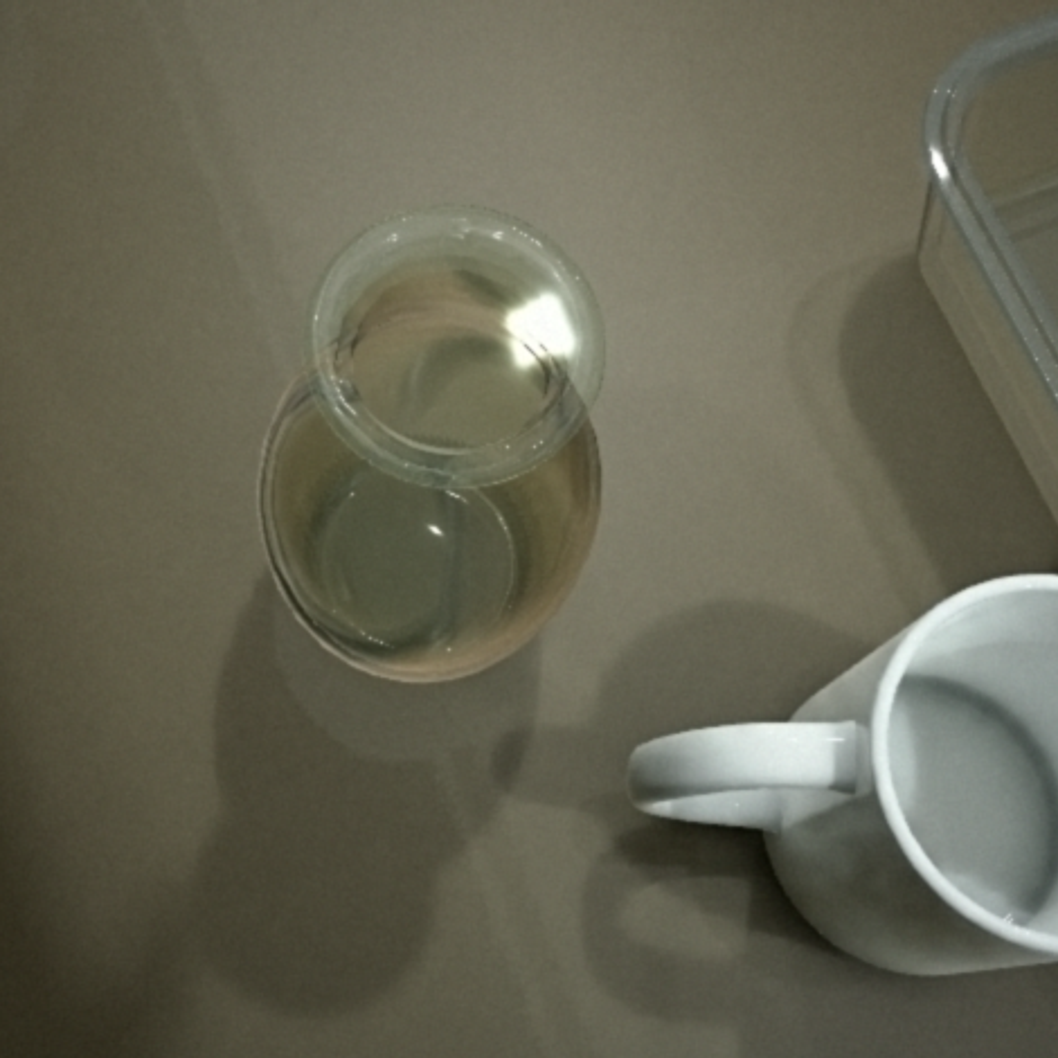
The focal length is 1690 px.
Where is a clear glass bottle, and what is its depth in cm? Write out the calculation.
Location: (410, 336)
Edges: (265, 438), (598, 448)
Size in pixels = √((598 - 265)² + (448 - 438)²) = 333 px
Actual size ≈ 7.4 cm
Depth = focal length · actual size / size in pixels = 1690 · 7.4 / 333 = 37.6 cm
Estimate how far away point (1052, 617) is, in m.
0.387
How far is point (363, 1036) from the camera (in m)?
0.434
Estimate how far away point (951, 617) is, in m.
0.367
